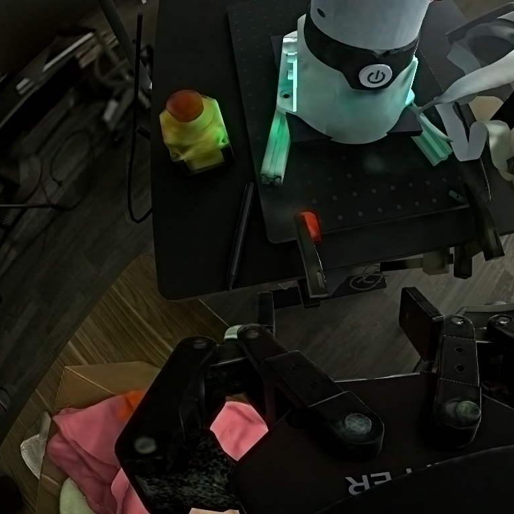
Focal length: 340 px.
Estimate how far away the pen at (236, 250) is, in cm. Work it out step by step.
True span ~ 13.8 cm
Edges: (228, 292), (251, 182)
Apparent span = sqrt((251 - 228)**2 + (292 - 182)**2) = 112 px
Depth = focal length * true span / apparent span = 340 * 13.8 / 112 = 41.9 cm
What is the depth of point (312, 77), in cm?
32.7
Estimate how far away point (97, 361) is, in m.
0.621
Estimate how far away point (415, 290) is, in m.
0.154
